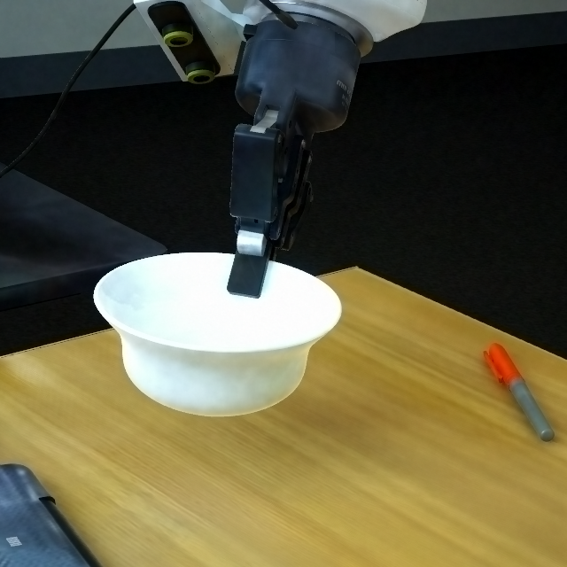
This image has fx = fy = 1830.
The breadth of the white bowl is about 11.9 cm.
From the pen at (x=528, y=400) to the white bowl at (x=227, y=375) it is 25.9 cm.
